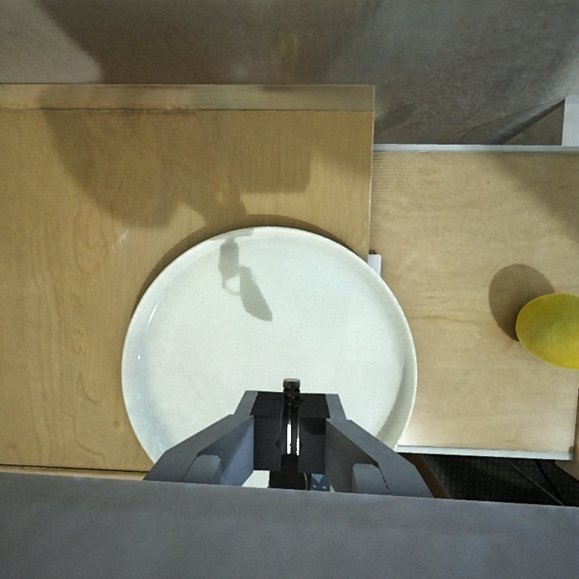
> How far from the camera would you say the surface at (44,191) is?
21.6cm
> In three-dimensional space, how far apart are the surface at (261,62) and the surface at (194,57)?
8.3cm
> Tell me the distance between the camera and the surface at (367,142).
20.5cm
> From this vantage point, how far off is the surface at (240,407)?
7.0cm
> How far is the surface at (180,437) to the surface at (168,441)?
1.2cm
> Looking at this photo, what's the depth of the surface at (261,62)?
27.7cm
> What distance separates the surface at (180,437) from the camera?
21.6cm
